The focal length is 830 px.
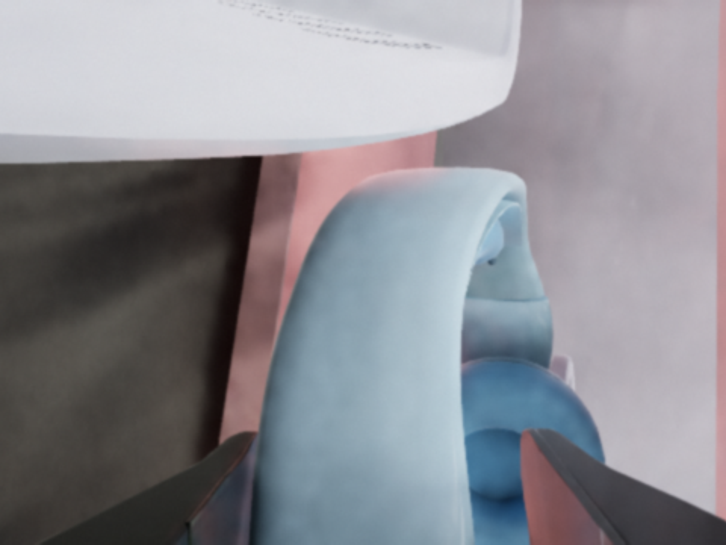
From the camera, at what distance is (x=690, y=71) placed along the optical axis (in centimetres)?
54.6

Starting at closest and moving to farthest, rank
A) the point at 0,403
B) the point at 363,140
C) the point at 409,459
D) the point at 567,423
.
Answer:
1. the point at 363,140
2. the point at 409,459
3. the point at 0,403
4. the point at 567,423

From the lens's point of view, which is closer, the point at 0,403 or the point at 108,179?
the point at 0,403

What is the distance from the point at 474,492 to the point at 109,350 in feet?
0.451

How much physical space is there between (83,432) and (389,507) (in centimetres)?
11.5

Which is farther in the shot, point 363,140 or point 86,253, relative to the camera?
point 86,253

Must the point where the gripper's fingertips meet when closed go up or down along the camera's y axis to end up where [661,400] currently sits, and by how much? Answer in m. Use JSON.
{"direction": "down", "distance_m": 0.045}

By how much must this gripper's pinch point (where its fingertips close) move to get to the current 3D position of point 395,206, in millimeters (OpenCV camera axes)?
(0, -64, 5)

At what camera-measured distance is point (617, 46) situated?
556mm

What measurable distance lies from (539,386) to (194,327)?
0.114 m

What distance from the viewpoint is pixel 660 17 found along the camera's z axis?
0.544 metres

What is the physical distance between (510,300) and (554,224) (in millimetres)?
332

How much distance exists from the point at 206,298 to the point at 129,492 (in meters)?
0.069

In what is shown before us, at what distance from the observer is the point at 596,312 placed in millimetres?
603

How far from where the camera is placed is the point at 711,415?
59.3cm

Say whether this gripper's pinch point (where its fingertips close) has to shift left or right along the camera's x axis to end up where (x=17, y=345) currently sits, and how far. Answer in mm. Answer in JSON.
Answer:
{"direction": "left", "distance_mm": 88}

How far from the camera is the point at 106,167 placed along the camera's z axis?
227 millimetres

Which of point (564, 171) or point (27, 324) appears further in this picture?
point (564, 171)

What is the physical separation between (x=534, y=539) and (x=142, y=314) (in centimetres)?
13.5

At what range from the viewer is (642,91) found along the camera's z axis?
0.558m

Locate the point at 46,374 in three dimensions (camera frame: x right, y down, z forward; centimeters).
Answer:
(-7.8, 2.5, 20.7)

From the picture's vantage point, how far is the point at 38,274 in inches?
8.01

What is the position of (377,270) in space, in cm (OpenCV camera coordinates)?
(0.3, 0.0, 16.7)

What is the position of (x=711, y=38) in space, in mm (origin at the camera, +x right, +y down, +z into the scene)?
(230, -154, 537)

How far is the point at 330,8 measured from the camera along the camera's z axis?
0.234m

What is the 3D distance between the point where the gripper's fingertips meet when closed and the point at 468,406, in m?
0.094

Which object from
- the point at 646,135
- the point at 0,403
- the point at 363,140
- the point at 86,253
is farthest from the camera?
the point at 646,135
